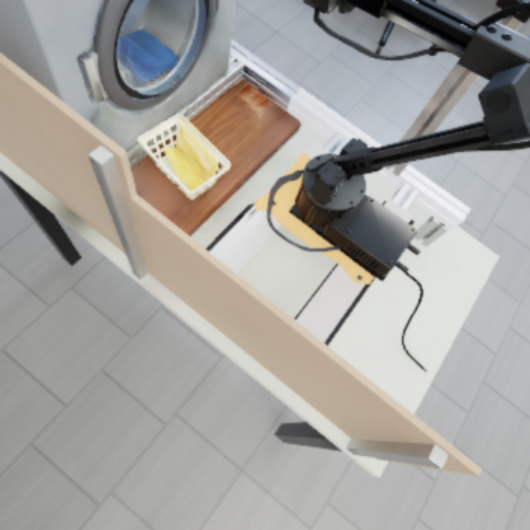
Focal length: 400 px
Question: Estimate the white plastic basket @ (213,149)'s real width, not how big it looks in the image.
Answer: 0.153 m

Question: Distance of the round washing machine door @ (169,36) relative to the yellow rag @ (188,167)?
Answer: 0.219 m

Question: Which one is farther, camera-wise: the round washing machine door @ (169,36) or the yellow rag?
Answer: the yellow rag

